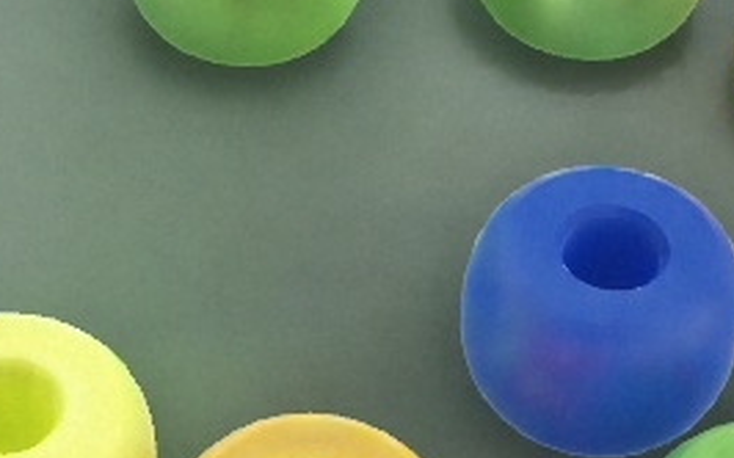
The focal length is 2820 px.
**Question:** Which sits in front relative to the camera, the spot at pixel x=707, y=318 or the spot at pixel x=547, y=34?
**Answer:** From the camera's viewpoint, the closer of the spot at pixel x=707, y=318 and the spot at pixel x=547, y=34 is the spot at pixel x=707, y=318.

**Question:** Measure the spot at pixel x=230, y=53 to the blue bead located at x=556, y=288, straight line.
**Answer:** The blue bead located at x=556, y=288 lies at a distance from the spot at pixel x=230, y=53 of about 2.3 inches.

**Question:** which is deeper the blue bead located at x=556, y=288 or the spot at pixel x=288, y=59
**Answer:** In terms of distance to the camera, between the blue bead located at x=556, y=288 and the spot at pixel x=288, y=59 the larger belongs to the spot at pixel x=288, y=59.

